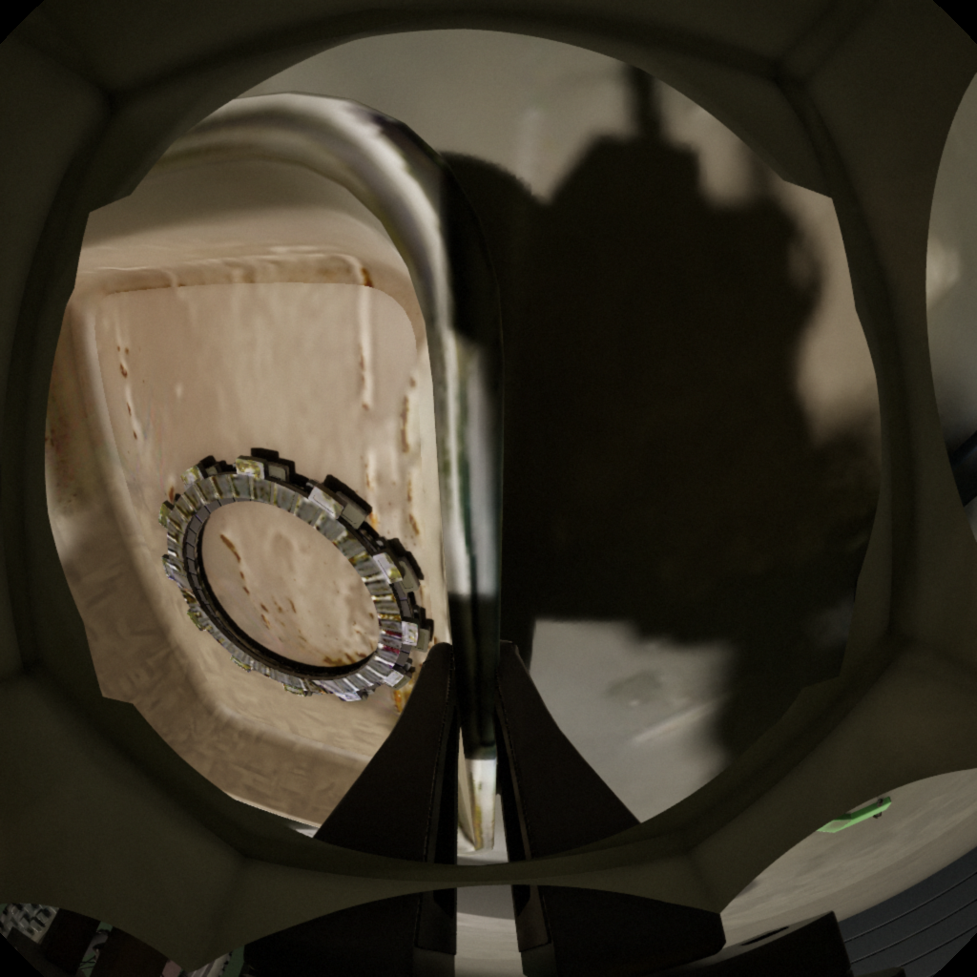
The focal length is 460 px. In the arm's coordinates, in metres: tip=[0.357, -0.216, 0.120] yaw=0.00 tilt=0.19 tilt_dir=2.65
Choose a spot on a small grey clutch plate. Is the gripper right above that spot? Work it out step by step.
Small grey clutch plate: at (325, 520)
Spot straight below the gripper: (497, 540)
Offset right in the image ≈ -0.055 m
Offset up in the image ≈ 0.011 m
Image right, in the arm's axes = (cos(yaw), sin(yaw)) = (cos(0.00), sin(0.00)) = (1.000, 0.000)
Image up, in the arm's axes = (-sin(yaw), cos(yaw)) = (0.000, 1.000)
Move = offset right * image right + offset up * image up = -0.055 * (1.000, 0.000) + 0.011 * (0.000, 1.000) = (-0.055, 0.011) m
New position = tip + move = (0.357, -0.216) + (-0.055, 0.011) = (0.302, -0.205) m
Length of the move = sqrt((-0.055)^2 + 0.011^2) = 0.056 m
Lined up (within 0.02 m)? 0.056 >= 0.02, so no
